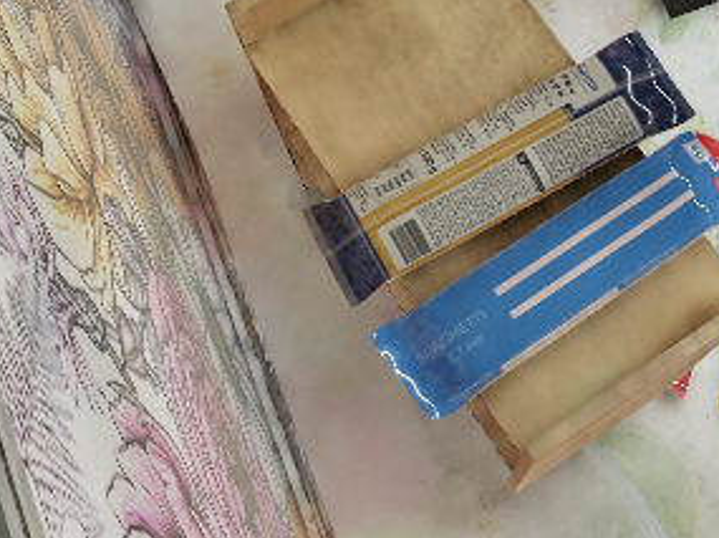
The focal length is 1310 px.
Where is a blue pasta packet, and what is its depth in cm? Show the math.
Position in the image: (616, 236)
Opposite edges: (531, 232), (587, 316)
Apparent size = sqrt((587 - 531)**2 + (316 - 232)**2) = 101 px
Real size ~ 7.1 cm
Distance = focal length * real size / apparent size = 1310 * 7.1 / 101 = 92.1 cm
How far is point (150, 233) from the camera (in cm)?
104.7
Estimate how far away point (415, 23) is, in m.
1.00
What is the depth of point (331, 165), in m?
0.97
